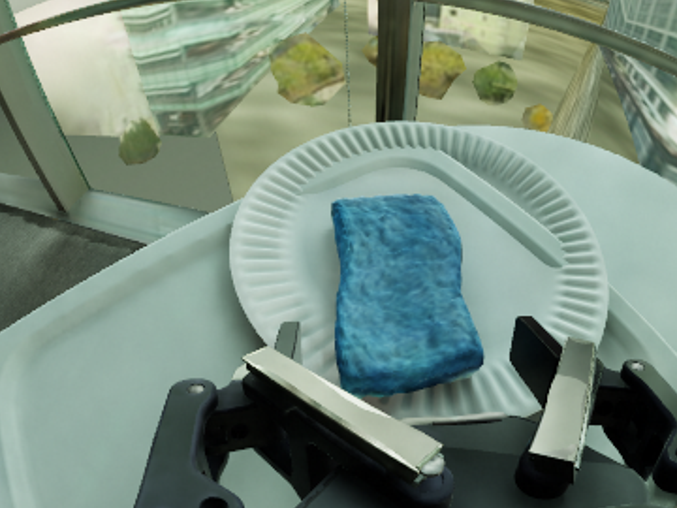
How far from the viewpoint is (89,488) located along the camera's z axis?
0.136 m

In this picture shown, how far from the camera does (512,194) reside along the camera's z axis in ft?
0.836

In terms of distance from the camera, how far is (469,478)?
2.89 inches

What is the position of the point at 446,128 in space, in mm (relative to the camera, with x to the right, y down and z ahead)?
(82, -96, 293)

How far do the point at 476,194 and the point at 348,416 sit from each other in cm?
20.6

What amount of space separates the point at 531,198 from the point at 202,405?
9.41 inches

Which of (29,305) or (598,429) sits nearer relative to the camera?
(598,429)

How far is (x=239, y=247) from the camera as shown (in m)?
0.216

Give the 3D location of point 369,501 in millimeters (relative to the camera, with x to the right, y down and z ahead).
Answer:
(6, 49, 69)

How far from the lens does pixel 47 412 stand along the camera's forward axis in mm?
159

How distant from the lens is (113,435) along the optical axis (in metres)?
0.155

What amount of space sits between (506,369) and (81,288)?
0.775 feet

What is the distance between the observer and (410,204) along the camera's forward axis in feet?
0.724

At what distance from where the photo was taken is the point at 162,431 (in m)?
0.083

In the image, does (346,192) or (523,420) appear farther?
(346,192)

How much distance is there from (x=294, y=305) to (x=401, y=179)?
0.120 meters

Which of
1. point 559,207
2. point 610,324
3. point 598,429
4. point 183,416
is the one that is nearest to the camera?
point 183,416
